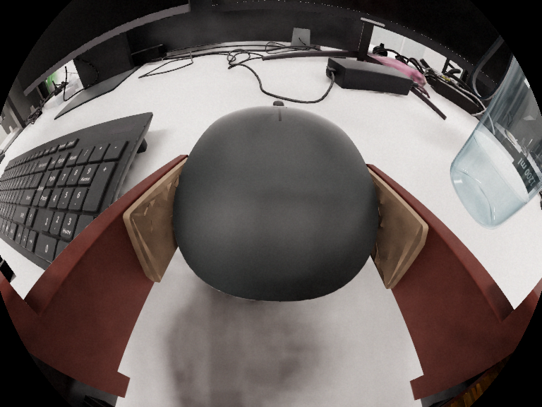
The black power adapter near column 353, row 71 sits 7.7 in from the camera.
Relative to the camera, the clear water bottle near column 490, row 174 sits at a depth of 3.1 in.
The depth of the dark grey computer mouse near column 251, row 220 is 1.8 in.
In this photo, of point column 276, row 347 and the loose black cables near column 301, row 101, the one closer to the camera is point column 276, row 347.
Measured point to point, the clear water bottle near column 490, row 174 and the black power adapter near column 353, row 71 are 7.7 in apart.
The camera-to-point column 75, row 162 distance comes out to 4.0 in.
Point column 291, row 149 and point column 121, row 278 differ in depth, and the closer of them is point column 121, row 278.
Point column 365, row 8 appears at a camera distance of 7.0 in.
